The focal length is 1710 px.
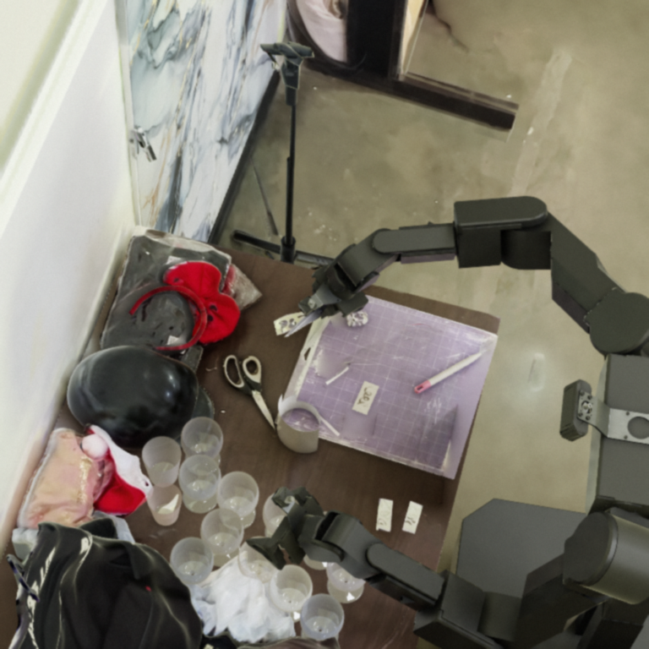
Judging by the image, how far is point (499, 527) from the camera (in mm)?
3695

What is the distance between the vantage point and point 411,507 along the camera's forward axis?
3145mm

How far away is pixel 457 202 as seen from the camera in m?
3.124

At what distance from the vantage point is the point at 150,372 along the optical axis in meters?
3.139

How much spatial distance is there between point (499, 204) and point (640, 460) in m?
0.634

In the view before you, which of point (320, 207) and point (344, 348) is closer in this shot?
point (344, 348)

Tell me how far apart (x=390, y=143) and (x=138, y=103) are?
1.440 m

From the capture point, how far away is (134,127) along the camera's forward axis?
3185 millimetres

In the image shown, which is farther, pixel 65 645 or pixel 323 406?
pixel 323 406

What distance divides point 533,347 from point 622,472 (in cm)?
155.4

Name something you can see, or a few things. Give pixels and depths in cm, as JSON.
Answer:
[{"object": "purple cutting mat", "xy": [436, 439], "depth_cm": 321.5}, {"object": "red bow headband", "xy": [209, 304], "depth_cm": 327.8}, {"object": "clear goblet", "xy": [321, 613], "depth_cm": 299.4}]

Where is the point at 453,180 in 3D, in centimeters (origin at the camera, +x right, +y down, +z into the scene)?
(33.6, -37.5, 445.1)

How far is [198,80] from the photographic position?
3.627 meters

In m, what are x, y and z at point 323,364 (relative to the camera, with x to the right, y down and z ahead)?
(-0.002, 0.077, 3.284)

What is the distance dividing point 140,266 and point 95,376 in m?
0.283

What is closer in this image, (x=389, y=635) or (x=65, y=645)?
(x=65, y=645)

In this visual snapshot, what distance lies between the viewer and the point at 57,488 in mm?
3042

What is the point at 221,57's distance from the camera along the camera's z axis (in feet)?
12.488
